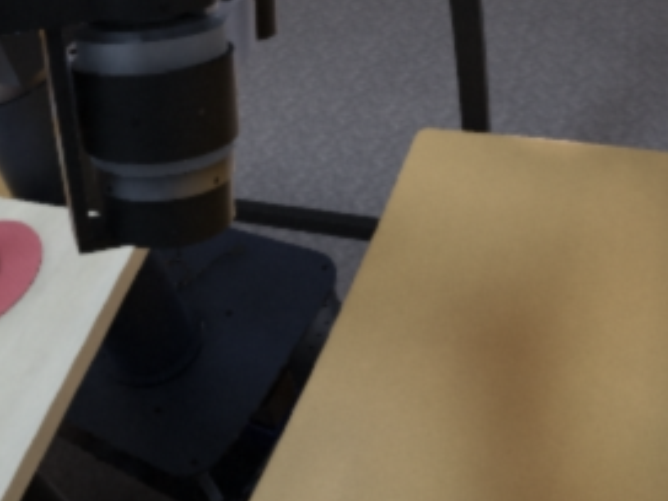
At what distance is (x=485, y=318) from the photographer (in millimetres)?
1009

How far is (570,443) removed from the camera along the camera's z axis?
855 mm

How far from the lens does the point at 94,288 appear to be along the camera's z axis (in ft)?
2.397

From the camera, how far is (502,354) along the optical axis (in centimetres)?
96.2

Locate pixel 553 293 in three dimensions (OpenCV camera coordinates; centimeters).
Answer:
(31.1, 6.2, 101.6)

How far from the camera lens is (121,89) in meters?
0.328

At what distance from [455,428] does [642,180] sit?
0.531 m

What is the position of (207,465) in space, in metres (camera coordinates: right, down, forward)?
(-0.184, 0.327, 1.080)

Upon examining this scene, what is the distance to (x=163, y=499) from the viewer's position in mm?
1339

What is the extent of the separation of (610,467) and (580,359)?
0.523 feet

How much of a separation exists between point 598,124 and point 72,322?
1.574 meters

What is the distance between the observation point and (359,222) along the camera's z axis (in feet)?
5.596

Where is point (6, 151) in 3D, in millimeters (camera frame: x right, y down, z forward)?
(-404, -122, 847)

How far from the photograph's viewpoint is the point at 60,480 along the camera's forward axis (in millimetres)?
1391

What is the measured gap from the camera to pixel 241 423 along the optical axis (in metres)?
1.125
